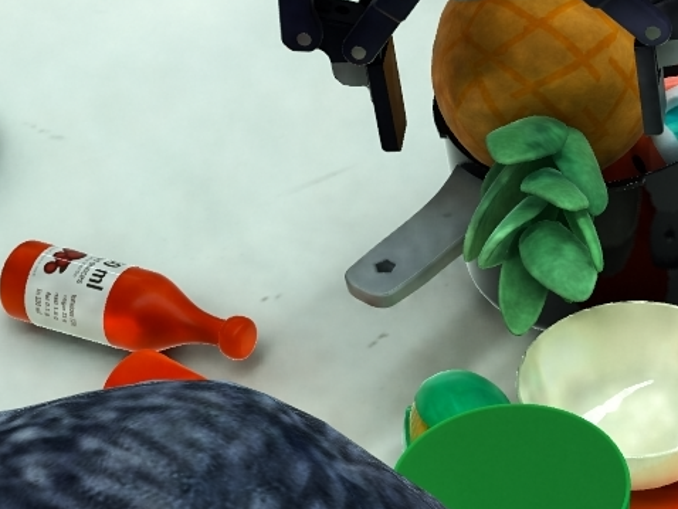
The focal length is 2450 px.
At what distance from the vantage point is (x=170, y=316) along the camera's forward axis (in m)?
0.95

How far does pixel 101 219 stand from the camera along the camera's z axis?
3.427 ft

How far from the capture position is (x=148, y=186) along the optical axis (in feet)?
3.47

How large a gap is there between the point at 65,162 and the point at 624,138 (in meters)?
0.29

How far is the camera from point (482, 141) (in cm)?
88.4

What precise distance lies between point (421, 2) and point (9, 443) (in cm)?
51.5

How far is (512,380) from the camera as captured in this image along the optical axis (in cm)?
93.5

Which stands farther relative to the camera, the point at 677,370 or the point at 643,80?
the point at 677,370

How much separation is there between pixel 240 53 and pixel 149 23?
55 mm

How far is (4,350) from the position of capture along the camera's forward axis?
98.6 cm

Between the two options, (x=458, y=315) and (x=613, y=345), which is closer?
(x=613, y=345)

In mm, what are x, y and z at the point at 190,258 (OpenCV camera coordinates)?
(-62, 2, 1016)

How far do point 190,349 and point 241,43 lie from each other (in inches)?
8.29

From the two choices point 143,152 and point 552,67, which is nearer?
point 552,67

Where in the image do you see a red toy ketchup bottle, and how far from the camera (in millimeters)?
(104, 287), 959 millimeters

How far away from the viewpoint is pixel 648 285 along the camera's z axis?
3.027 ft

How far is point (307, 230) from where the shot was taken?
102.1 cm

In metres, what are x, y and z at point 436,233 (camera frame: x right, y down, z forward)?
(0.035, -0.008, 0.887)
